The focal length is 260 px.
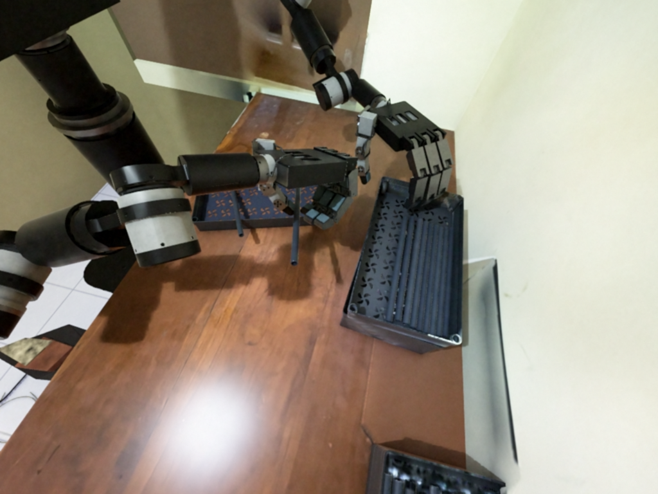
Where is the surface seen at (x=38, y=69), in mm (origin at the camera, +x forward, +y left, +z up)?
(481, 539, 329)

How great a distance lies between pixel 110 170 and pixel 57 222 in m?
0.45

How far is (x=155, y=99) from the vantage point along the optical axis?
119.1 cm

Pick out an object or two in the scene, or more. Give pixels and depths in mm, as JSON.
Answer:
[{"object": "black rod", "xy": [293, 261], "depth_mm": 427}]

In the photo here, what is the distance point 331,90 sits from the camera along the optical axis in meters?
0.66

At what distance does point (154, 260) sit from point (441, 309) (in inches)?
18.57

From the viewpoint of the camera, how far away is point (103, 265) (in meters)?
1.00

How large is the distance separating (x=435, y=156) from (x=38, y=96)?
74.09 inches

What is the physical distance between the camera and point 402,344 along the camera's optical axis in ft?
1.78

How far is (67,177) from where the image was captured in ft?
4.84

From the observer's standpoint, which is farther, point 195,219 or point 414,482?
point 195,219

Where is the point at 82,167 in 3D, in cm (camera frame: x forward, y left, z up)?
(154.4, 146.5, 47.2)

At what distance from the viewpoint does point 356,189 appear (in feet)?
1.63

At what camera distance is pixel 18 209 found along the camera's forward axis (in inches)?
50.96

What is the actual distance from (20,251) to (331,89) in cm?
65.8

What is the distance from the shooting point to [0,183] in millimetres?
1210

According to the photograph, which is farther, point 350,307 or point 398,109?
point 398,109

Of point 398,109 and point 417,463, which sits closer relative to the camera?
point 417,463
